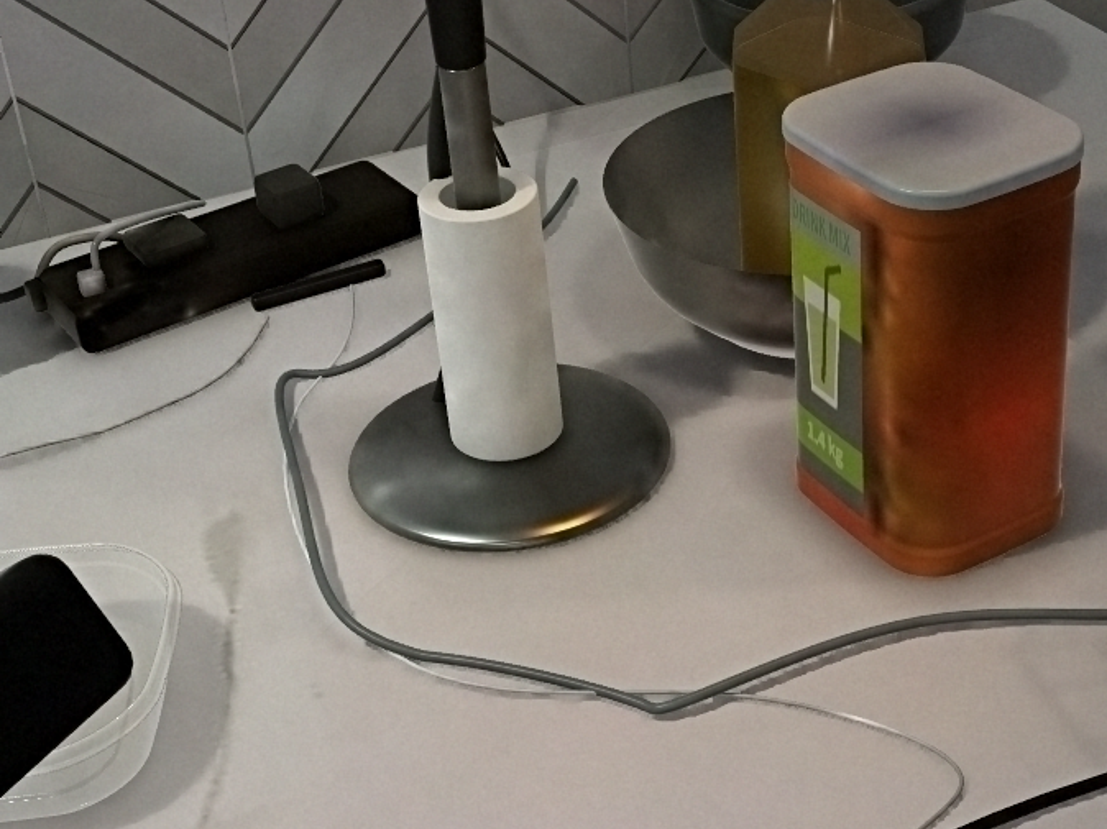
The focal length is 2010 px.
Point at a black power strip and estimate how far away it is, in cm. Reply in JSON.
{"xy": [214, 266], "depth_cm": 129.7}
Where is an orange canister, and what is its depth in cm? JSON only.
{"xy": [966, 393], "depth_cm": 96.7}
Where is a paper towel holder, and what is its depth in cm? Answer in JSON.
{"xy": [493, 457], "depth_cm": 110.3}
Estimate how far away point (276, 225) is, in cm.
133.7
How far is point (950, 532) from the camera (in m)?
1.007
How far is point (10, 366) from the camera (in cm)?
126.5
